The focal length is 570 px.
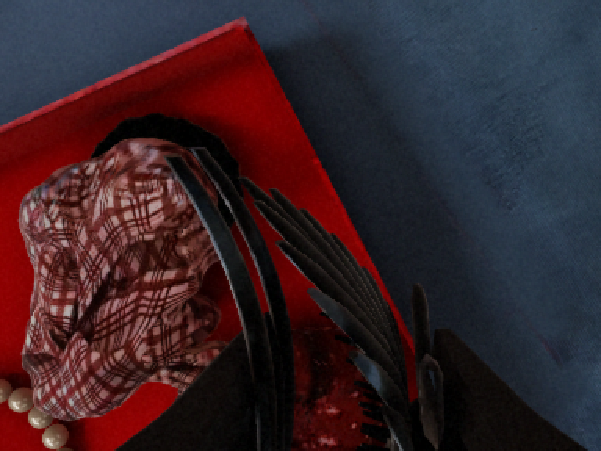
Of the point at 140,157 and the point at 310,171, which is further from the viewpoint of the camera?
the point at 310,171

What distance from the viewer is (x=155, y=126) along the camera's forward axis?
215 millimetres

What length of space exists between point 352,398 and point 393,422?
11.5 cm

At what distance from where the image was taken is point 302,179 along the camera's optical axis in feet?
0.73

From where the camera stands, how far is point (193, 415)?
7.6 cm

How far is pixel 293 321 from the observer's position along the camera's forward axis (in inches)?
8.87

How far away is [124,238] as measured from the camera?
7.49 inches

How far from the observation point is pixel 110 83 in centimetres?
19.3

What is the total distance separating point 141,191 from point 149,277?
27mm

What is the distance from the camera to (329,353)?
0.20 meters

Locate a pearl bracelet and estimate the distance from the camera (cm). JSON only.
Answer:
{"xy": [17, 404], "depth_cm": 22.4}

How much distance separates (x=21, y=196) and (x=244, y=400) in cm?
17.4

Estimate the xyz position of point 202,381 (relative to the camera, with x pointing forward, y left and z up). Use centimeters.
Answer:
(8.6, 1.4, -2.3)

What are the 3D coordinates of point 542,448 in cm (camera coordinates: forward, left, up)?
(6.5, -2.9, -2.6)

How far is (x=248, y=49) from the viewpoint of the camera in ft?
0.70

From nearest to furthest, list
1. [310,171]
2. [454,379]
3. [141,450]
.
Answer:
[141,450], [454,379], [310,171]

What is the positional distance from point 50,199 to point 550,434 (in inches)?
6.82

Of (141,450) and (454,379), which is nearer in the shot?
(141,450)

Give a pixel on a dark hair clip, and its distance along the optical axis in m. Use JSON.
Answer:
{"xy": [321, 256], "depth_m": 0.098}
